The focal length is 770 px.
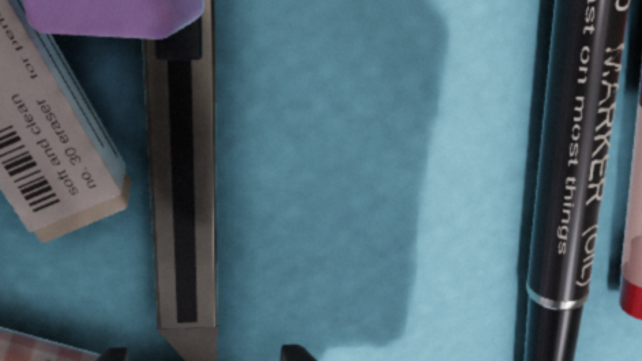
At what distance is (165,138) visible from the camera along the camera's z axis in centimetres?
12.0

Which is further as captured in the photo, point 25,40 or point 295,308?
point 295,308

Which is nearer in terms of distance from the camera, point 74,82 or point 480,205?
point 74,82

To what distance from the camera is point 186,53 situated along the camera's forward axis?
0.112 metres

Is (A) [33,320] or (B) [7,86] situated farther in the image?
(A) [33,320]

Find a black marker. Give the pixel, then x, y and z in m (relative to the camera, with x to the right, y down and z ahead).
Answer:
(582,32), at (0.039, -0.022, 0.117)

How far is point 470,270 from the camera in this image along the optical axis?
148mm

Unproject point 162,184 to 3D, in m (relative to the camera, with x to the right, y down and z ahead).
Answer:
(-0.026, 0.001, 0.124)

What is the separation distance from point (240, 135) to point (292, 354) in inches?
1.53

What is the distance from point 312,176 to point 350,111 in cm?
1.3

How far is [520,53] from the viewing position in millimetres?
129

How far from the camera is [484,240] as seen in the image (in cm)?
14.5

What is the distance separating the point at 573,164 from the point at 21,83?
0.283 feet

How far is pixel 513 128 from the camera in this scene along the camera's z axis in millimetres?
135

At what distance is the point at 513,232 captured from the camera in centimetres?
14.5

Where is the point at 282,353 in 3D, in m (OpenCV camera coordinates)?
(-0.005, 0.024, 0.109)

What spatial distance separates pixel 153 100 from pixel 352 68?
3.2 centimetres

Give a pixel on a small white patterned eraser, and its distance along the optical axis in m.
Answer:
[66,154], 0.113 m

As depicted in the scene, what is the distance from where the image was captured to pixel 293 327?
0.148 m
